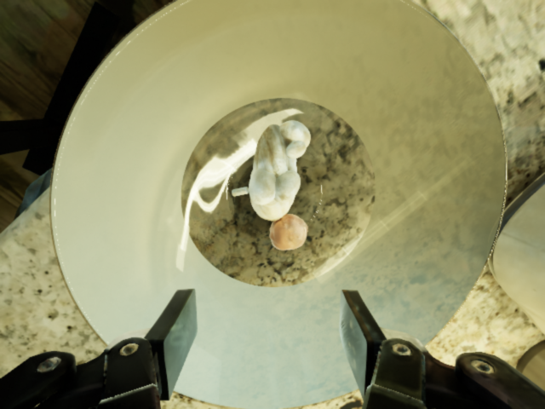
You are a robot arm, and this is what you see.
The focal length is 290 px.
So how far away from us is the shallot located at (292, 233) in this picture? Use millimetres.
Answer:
249
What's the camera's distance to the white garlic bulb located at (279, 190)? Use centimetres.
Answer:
22.6
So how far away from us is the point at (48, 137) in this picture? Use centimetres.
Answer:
92.1
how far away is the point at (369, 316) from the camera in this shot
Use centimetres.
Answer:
10.3
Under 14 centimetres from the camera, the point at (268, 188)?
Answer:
no
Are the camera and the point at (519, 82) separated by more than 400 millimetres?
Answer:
no
